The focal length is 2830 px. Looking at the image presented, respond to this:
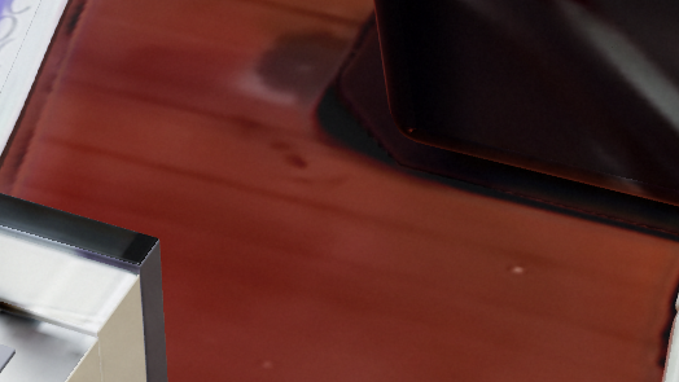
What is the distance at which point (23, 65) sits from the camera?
24.82 inches

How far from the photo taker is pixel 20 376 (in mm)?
384

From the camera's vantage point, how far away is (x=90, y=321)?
39.0 cm

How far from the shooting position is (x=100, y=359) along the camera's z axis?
392 millimetres

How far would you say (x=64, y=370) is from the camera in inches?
15.13

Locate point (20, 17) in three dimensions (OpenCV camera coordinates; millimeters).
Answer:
(-73, -40, 643)

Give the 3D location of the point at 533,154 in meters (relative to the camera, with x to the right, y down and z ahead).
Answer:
(0.040, -0.008, 0.587)

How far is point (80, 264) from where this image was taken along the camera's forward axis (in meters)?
0.399

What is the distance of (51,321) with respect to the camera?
39.1cm

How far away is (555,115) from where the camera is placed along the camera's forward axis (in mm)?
578

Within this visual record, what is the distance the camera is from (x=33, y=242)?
40.3cm

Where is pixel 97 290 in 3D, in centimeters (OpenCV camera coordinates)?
(-3.4, 1.4, 39.5)
